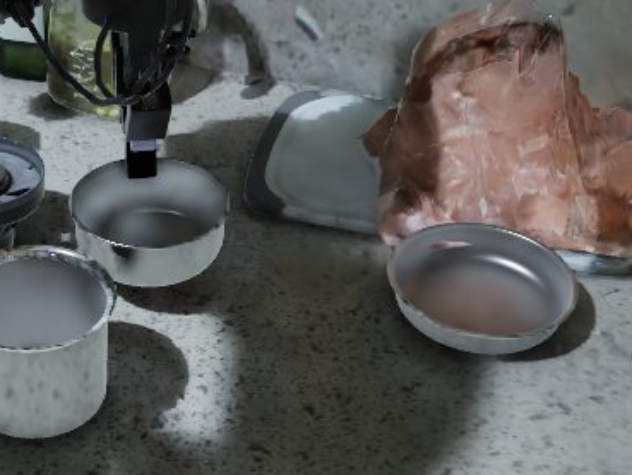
Of the white flat board located at 295,158 and the spot at 331,316, nearest the camera position is the spot at 331,316.
Comparing the silver bowl located at 141,234 with the steel cup located at 55,357, the object at greater depth is the silver bowl.
The camera depth at the spot at 334,306 is 0.977 m.
The segment joining the spot at 197,150 and the white flat board located at 295,158 has a length of 0.083 m.
